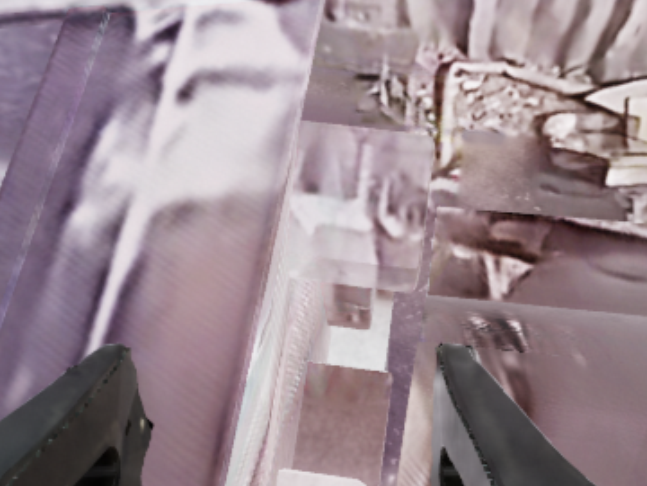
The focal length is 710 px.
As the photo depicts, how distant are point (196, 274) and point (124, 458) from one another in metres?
0.057

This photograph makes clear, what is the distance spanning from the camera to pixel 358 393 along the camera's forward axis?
55.1 centimetres

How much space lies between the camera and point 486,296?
372mm

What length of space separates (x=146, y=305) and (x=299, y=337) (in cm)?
36.2

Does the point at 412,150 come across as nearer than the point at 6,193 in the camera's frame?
No

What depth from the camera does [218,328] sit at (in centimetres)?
14.1

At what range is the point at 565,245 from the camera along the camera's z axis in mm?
379

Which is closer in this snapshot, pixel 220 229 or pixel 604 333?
pixel 220 229

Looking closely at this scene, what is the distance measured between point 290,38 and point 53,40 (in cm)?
21.6

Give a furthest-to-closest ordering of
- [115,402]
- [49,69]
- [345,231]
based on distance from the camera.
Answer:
[345,231]
[49,69]
[115,402]

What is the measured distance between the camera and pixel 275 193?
153 millimetres

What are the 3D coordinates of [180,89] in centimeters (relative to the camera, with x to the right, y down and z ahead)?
(-3.3, -3.5, 16.6)

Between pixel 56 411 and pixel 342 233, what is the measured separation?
302 millimetres

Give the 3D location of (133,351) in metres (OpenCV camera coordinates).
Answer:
(-0.037, 0.021, 0.139)

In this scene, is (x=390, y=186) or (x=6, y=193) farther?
(x=390, y=186)

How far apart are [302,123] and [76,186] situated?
262 mm

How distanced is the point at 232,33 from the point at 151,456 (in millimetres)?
99

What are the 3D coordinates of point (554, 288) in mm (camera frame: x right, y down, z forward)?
(122, 24, 369)

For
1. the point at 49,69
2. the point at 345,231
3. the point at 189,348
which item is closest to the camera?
the point at 189,348

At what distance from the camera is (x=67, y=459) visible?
0.077 m

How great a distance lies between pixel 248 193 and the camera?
15.4cm

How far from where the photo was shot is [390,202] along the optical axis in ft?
1.261

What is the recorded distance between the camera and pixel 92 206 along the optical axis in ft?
0.505
